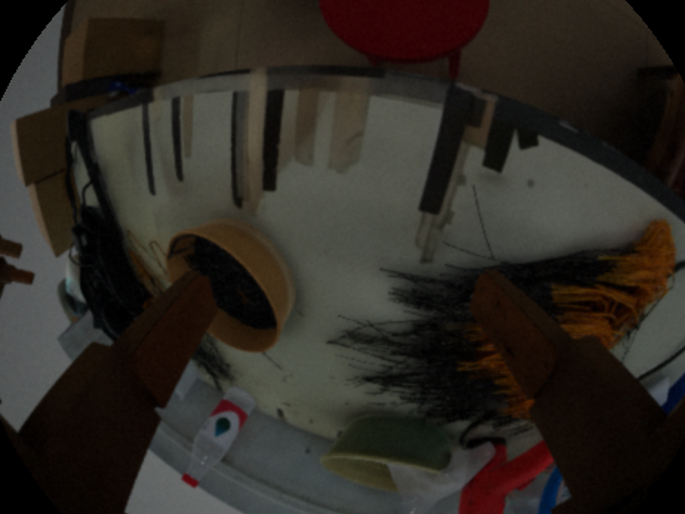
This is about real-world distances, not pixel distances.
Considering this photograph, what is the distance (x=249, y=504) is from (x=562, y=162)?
63.9 cm

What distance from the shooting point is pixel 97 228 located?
30.7 centimetres

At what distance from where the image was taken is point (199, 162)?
21.5 cm

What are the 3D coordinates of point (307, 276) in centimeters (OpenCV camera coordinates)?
(-3.2, 1.8, 24.0)

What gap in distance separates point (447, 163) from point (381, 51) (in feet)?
1.15

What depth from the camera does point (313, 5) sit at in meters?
0.63

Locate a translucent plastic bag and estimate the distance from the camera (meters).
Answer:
(439, 485), 0.227 meters

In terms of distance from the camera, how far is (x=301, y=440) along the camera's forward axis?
448 mm

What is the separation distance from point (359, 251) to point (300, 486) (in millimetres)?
476

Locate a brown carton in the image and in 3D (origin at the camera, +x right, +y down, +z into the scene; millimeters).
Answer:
(146, 43), at (-992, -1076, 739)

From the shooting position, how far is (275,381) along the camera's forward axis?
1.233ft

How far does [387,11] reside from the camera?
11.99 inches

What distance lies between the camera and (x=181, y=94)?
0.18 m

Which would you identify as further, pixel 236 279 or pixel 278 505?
pixel 278 505

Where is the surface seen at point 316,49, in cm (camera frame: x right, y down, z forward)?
(-9.5, -73.3, 72.4)

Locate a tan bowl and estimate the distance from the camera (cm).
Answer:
[258, 254], 21.1 cm

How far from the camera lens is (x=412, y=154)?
0.522ft

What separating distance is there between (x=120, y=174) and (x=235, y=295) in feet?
0.83

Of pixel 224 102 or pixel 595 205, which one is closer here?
pixel 595 205

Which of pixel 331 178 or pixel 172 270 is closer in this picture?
pixel 331 178
